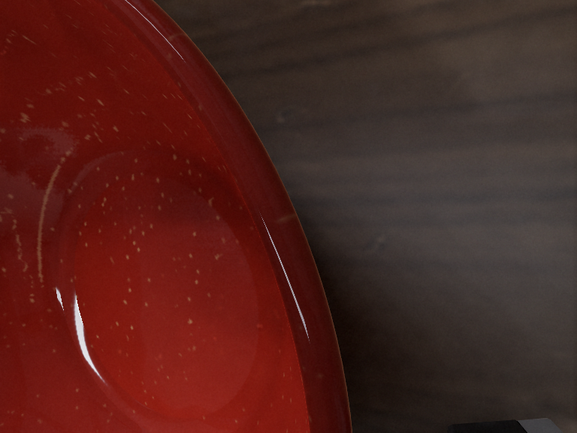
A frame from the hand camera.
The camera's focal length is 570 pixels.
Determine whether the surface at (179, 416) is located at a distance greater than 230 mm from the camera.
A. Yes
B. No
B

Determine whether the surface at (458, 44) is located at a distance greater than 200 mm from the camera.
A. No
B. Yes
A

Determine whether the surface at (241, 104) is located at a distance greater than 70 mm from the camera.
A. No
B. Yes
B

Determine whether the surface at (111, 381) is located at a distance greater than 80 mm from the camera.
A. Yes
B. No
A

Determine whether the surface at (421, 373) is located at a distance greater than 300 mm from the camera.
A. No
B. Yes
A

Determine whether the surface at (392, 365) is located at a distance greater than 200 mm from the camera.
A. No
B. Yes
A

